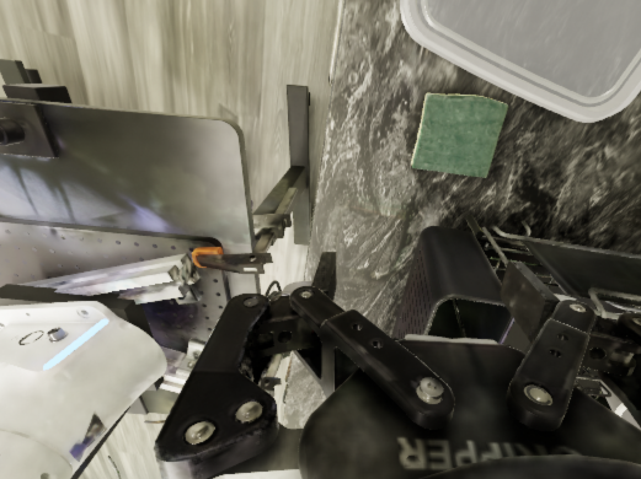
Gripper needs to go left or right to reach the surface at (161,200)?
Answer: Left
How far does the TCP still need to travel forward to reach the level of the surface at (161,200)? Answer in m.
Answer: 0.236 meters
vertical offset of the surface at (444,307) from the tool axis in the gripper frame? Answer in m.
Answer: Down by 0.122 meters
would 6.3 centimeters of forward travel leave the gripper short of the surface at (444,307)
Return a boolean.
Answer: True
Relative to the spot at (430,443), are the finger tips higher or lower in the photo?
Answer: Higher
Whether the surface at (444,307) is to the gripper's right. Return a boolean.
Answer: True
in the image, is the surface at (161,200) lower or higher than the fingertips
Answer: Higher
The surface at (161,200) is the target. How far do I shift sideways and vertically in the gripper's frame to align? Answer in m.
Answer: Left by 0.300 meters / down by 0.032 meters
